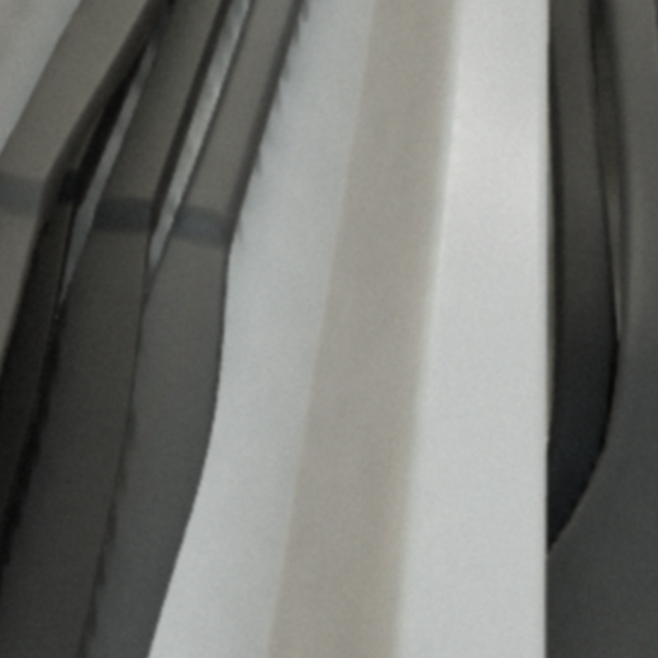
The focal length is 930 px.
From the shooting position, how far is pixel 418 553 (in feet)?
0.21

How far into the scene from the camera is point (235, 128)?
13.3 centimetres

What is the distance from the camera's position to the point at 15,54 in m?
0.12

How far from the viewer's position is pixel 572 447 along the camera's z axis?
0.10 meters

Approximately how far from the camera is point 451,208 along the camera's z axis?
0.09 m

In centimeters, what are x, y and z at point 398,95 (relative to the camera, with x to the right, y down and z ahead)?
(0.7, -2.5, 10.9)

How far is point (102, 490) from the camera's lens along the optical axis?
0.10m

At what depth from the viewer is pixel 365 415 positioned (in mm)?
80

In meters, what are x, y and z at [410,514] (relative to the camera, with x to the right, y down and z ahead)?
(0.006, 0.013, 0.066)

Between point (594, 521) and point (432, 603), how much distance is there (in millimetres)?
37

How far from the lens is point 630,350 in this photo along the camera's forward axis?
0.340 ft

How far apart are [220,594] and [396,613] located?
0.03m

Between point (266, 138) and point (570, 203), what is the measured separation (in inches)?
1.72

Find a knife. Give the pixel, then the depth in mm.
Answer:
(18, 208), 113 mm

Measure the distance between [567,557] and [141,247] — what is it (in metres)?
0.06
